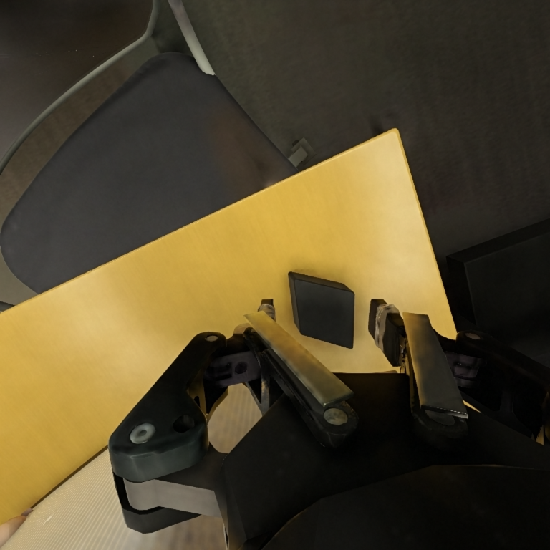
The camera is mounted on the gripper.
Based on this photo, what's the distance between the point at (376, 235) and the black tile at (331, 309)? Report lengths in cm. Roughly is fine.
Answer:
6
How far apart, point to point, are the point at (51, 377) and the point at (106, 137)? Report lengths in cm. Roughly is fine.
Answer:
31
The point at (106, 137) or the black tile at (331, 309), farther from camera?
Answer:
point at (106, 137)
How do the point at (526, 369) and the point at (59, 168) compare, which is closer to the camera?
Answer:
point at (526, 369)
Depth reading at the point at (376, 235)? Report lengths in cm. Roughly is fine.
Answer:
21
